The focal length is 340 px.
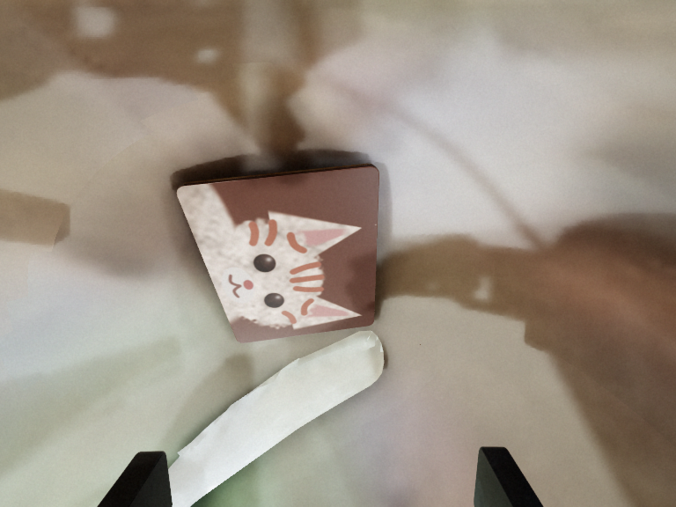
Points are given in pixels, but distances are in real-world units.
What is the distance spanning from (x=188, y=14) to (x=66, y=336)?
5.51 inches

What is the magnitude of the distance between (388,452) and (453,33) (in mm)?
208

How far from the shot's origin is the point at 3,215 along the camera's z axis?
103 mm

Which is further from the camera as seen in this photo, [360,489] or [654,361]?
[360,489]

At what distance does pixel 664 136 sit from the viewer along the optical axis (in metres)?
0.073

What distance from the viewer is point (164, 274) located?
0.163 meters

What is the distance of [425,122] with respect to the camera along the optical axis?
0.112 m

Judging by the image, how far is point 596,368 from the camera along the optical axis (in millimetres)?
137

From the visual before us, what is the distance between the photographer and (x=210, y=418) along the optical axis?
0.634 ft

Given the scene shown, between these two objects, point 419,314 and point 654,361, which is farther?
point 419,314

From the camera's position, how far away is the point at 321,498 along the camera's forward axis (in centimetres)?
19.5

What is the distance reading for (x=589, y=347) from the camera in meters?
0.138

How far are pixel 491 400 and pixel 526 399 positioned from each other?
18 mm

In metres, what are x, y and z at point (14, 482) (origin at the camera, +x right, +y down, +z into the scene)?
(-0.128, 0.091, 0.134)

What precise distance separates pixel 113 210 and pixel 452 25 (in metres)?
0.128

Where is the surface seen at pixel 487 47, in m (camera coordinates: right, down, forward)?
(0.033, -0.046, 0.076)

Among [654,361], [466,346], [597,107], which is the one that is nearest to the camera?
[597,107]
